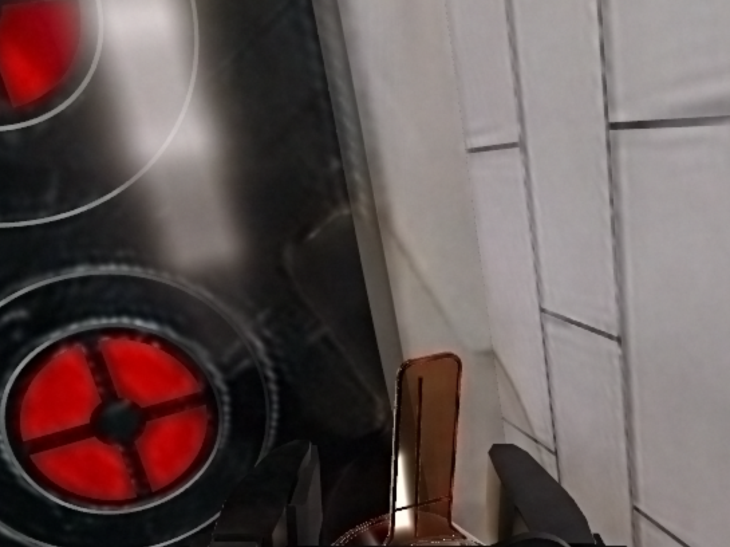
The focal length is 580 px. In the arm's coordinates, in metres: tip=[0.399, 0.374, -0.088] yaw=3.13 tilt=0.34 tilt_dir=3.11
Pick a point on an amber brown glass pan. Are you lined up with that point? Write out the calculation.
Amber brown glass pan: pixel (419, 429)
Spot straight below the gripper: (397, 473)
Error right in the image ≈ 0.007 m
Error up in the image ≈ 0.013 m
Image right, in the arm's axes = (cos(yaw), sin(yaw)) = (cos(3.13), sin(3.13)) = (-1.000, 0.012)
Image up, in the arm's axes = (-sin(yaw), cos(yaw)) = (-0.012, -1.000)
Move = error right · image right + error up · image up = 0.007 · (-1.000, 0.012) + 0.013 · (-0.012, -1.000) = (-0.007, -0.013) m
Target = tip + move = (0.399, 0.374) + (-0.007, -0.013) = (0.392, 0.361) m
Length of the move = √((-0.007)² + (-0.013)²) = 0.015 m
Lined up (within 0.02 m)? 0.015 < 0.02, so yes
